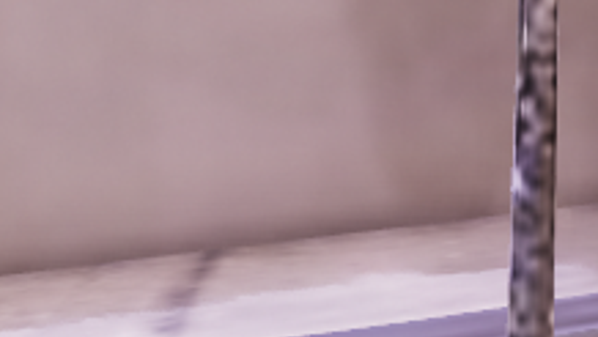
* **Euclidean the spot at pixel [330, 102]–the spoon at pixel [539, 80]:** 20 cm
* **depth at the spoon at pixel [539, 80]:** 16 cm
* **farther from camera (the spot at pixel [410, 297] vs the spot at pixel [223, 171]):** the spot at pixel [223, 171]
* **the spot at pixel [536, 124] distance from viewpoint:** 16 cm
